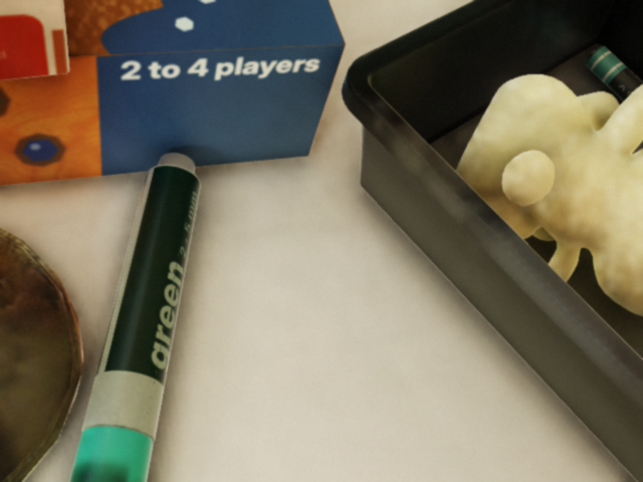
I want to know how far the green marker at (163, 200) is from the battery at (627, 82).
A. 32.0 centimeters B. 6.9 centimeters C. 19.2 centimeters D. 11.5 centimeters
=> C. 19.2 centimeters
Please report the distance between the lens and the green marker at (163, 200).
A. 21.8 centimeters B. 37.0 centimeters
=> A. 21.8 centimeters
From this vantage point, how far off is the battery at (627, 82)?
A. 29.8 centimeters B. 15.6 centimeters
=> A. 29.8 centimeters
Does the surface at (412, 370) or the surface at (482, 213) sit farther from the camera?
A. the surface at (482, 213) B. the surface at (412, 370)
=> B. the surface at (412, 370)
How far away from the viewer does the surface at (126, 187) sit?
A. 23.8 centimeters B. 3.4 centimeters C. 6.5 centimeters D. 12.4 centimeters
=> A. 23.8 centimeters
what is distance of the surface at (491, 240) to the camera
A. 9.4 centimeters B. 19.6 centimeters C. 40.5 centimeters
=> B. 19.6 centimeters
